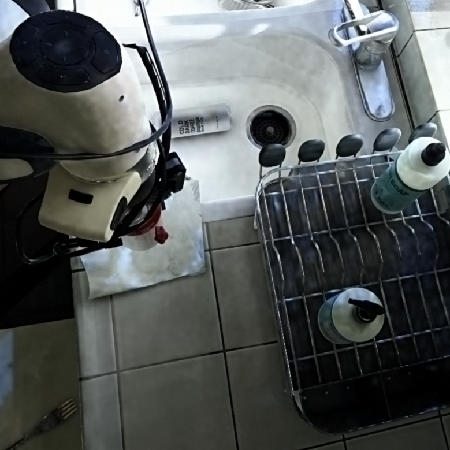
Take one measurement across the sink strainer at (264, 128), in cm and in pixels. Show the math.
Physical span ≈ 8.7 cm
Opposite edges: (250, 130), (289, 125)
Apparent span = √((289 − 250)² + (130 − 125)²) = 39 px
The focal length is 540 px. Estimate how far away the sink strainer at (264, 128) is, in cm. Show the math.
Distance from the camera = focal length × physical span / apparent span = 540 × 8.7 / 39 = 120.5 cm
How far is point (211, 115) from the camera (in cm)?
106.9
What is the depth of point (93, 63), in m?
0.37
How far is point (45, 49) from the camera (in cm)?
36.2
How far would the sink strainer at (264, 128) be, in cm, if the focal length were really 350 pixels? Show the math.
Distance from the camera = focal length × physical span / apparent span = 350 × 8.7 / 39 = 78.1 cm
